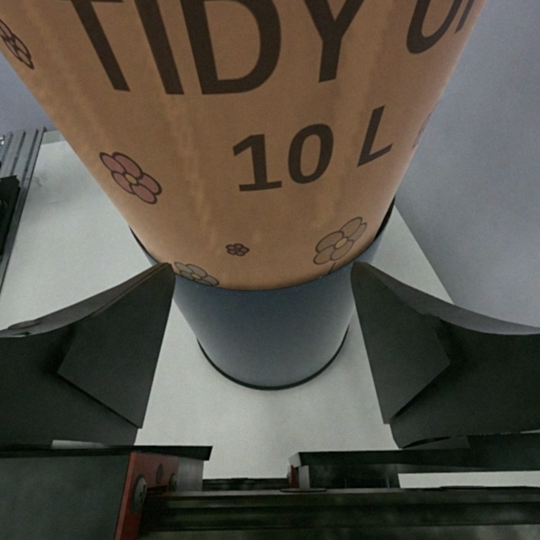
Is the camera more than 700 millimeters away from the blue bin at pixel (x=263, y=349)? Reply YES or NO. NO
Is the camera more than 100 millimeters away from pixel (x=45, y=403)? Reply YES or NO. NO
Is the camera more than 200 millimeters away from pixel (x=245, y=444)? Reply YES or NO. YES
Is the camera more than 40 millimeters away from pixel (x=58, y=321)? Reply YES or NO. YES
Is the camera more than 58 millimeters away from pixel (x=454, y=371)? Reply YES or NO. YES
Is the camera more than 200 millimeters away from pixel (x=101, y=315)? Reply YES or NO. NO
